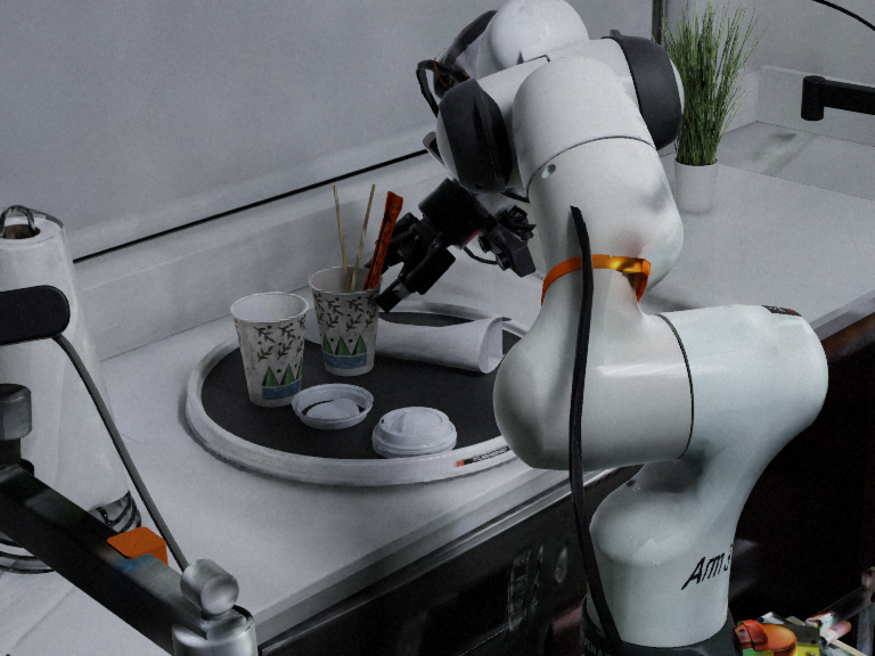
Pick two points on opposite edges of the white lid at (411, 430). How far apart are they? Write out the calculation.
Real size ≈ 8.9 cm
Opposite edges: (373, 430), (455, 430)
Apparent size = 455 - 373 = 82 px
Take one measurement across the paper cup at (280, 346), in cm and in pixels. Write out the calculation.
Real size ≈ 7.3 cm
Opposite edges: (241, 356), (303, 341)
Apparent size = sqrt((303 - 241)^2 + (356 - 341)^2) = 64 px
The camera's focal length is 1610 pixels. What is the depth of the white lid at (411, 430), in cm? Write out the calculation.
Distance = focal length * real size / apparent size = 1610 * 8.9 / 82 = 174.7 cm
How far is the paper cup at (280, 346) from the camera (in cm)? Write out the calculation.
Distance = focal length * real size / apparent size = 1610 * 7.3 / 64 = 183.6 cm
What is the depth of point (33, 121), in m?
1.965
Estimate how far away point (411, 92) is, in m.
2.410
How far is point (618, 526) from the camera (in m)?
1.227
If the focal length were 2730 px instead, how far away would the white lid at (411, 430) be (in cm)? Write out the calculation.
Distance = focal length * real size / apparent size = 2730 * 8.9 / 82 = 296.3 cm
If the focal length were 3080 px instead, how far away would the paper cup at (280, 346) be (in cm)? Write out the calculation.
Distance = focal length * real size / apparent size = 3080 * 7.3 / 64 = 351.3 cm
